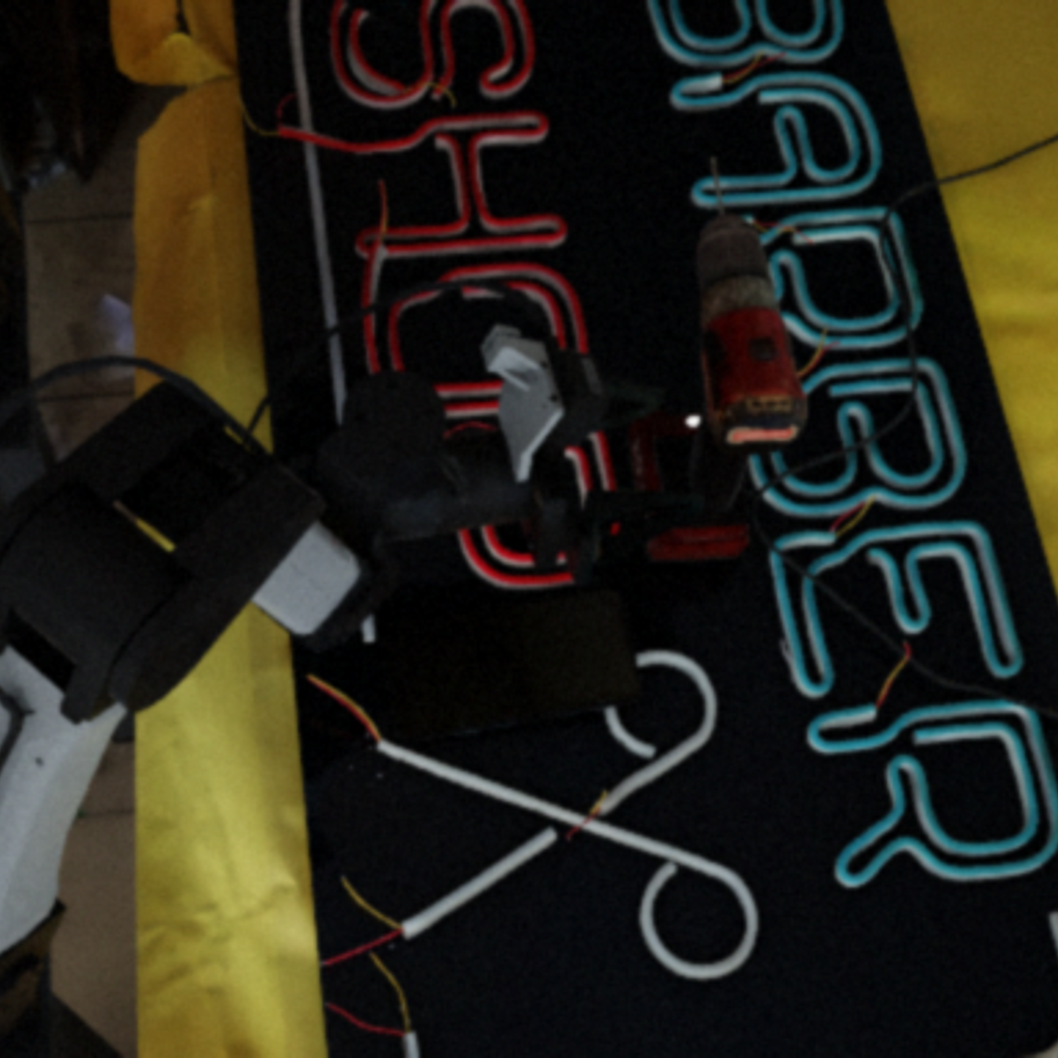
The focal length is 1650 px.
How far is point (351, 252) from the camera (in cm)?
118.8
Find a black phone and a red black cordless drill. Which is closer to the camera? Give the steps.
Black phone: pixel (469, 687), depth ≈ 104.8 cm
Red black cordless drill: pixel (753, 387), depth ≈ 90.6 cm
Depths: 90.6 < 104.8
Answer: red black cordless drill
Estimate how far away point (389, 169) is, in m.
1.219
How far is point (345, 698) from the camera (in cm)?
101.0
